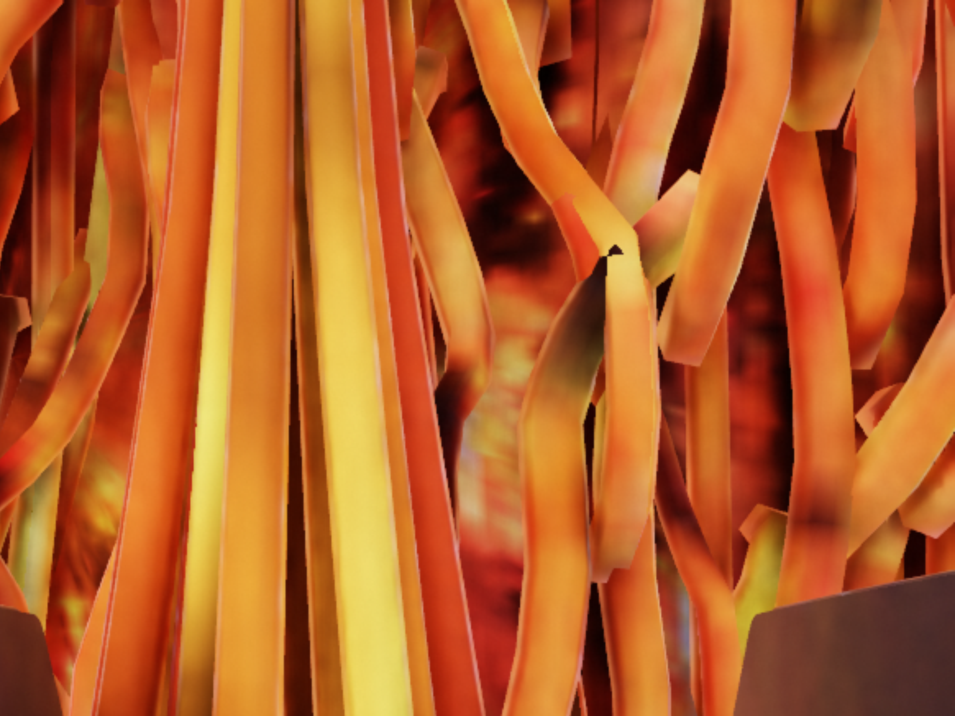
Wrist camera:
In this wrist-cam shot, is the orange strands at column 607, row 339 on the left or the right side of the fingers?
Right for the orange strands at column 607, row 339.

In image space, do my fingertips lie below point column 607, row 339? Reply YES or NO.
YES.

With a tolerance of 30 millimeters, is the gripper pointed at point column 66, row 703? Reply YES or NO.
NO

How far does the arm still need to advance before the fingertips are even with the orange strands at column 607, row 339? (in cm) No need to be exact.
Still 4 centimeters.

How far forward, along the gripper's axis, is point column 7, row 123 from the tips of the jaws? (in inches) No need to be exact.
3 inches from the fingertips.

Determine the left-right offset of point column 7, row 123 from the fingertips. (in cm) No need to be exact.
Something like 5 centimeters to the left.

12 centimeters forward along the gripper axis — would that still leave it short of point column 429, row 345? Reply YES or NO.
NO

